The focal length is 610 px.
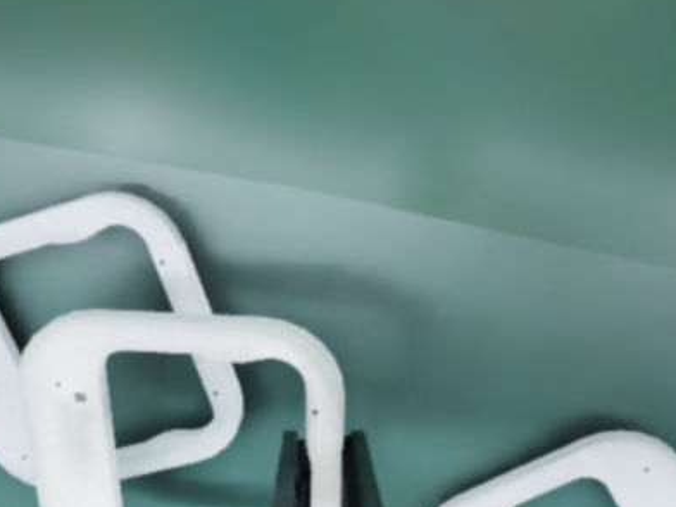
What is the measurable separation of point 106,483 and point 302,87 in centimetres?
12.7

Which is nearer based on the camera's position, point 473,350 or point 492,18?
point 492,18

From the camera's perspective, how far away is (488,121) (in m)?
0.18

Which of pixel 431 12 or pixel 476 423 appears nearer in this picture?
pixel 431 12

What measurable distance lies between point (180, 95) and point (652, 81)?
131mm

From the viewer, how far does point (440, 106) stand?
0.574ft

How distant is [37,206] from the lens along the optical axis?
0.18 meters

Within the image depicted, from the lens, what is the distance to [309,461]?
15.5 centimetres

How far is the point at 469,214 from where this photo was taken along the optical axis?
18.3cm

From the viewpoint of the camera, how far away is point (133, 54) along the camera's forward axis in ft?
0.56

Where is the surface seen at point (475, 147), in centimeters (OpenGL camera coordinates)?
(3.9, 3.0, -17.8)

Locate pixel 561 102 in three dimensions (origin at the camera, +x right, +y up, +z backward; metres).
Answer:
(0.062, 0.042, -0.174)

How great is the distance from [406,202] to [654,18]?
8.0cm

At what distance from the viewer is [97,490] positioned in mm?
171

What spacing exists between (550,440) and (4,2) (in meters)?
0.21

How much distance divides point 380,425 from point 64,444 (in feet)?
0.33

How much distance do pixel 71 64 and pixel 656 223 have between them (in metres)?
0.18

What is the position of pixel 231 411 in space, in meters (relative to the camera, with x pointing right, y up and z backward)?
(-0.034, -0.051, -0.192)

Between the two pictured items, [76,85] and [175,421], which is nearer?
[76,85]

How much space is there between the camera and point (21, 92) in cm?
17.6

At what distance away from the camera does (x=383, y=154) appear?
0.18 m
